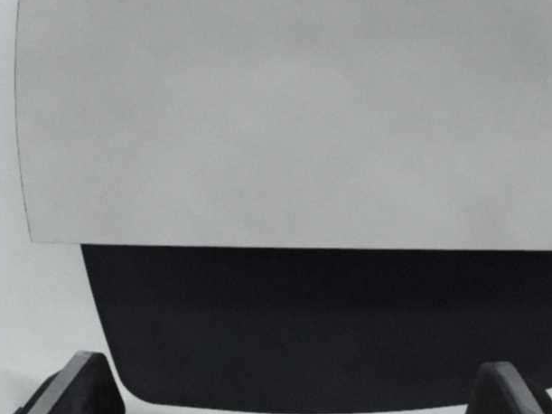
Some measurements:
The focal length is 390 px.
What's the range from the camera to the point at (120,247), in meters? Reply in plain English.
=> The distance between the lens and the point at (120,247) is 0.185 m.
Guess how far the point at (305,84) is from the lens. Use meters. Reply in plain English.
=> The point at (305,84) appears at a camera distance of 0.085 m.
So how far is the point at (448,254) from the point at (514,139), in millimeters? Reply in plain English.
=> The estimated distance from the point at (514,139) to the point at (448,254) is 97 mm.
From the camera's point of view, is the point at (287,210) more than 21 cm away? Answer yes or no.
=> no
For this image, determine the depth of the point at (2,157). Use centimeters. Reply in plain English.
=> The point at (2,157) sits 18.5 cm from the camera.
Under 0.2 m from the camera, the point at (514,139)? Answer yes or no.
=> yes
